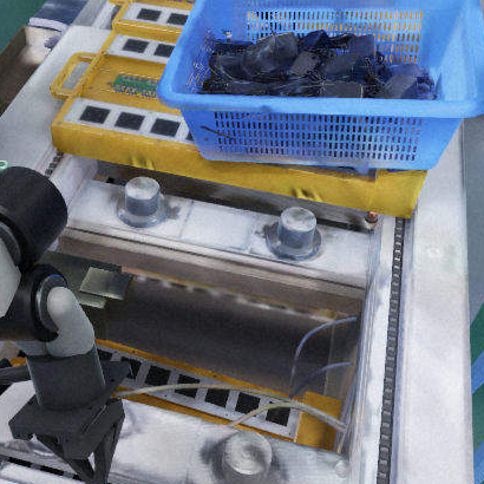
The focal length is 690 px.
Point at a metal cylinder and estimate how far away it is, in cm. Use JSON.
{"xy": [139, 197], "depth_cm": 108.1}
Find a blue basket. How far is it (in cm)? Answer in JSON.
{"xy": [423, 98], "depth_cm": 96.5}
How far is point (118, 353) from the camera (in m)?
1.286
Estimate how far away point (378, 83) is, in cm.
96.2
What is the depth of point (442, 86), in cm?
101.4
